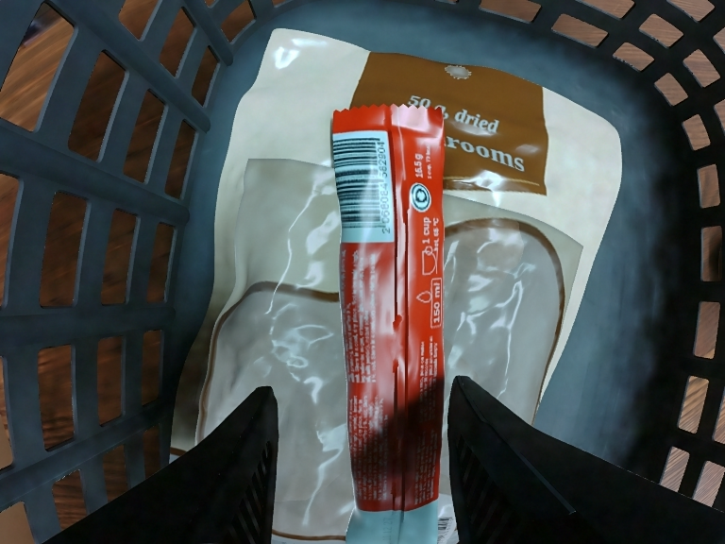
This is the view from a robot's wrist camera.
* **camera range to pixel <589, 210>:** 4.4 inches
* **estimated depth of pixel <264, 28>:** 5.1 inches
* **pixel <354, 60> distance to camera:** 4.7 inches
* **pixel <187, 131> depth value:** 6.6 inches
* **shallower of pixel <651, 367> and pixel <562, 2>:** Pixel <562, 2>
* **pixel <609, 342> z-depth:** 5.7 inches
